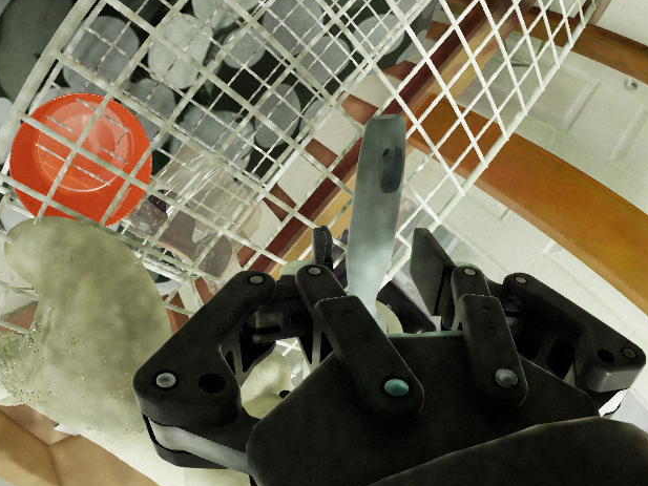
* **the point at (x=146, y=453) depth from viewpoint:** 11.8 cm
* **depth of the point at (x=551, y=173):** 36.8 cm
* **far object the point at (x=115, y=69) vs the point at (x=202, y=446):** the point at (x=115, y=69)
